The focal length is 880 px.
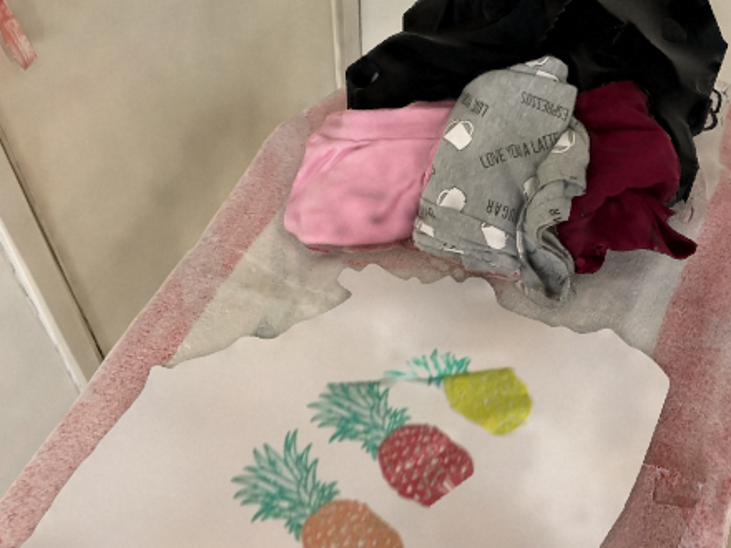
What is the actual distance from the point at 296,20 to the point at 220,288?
770 millimetres

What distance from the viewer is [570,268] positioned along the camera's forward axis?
907 mm

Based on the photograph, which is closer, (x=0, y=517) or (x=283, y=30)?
(x=0, y=517)

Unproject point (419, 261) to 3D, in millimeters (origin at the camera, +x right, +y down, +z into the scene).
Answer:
(60, -14, 971)

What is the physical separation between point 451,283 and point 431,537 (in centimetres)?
29.3

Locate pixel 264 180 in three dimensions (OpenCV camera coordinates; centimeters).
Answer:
(-12.3, -11.4, 107.3)

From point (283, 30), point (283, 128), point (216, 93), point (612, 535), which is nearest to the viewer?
point (612, 535)

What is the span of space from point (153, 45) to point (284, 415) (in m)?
0.591

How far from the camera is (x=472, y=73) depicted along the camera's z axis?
0.919 meters

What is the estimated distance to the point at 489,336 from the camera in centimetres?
89.9

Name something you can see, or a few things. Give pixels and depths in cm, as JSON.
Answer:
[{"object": "crumpled maroon garment", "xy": [612, 117], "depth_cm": 90.6}, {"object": "grey garment", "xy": [472, 203], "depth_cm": 89.2}, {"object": "folded pink garment", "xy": [366, 186], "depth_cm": 96.1}]

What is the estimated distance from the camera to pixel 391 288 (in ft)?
3.091

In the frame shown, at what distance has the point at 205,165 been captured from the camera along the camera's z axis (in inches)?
55.51

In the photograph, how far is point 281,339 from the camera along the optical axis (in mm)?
913

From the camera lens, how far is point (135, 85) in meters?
1.169

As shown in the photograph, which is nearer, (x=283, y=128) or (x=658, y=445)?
(x=658, y=445)

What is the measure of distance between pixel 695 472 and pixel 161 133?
0.844 metres

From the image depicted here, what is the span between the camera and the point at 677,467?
2.654 feet
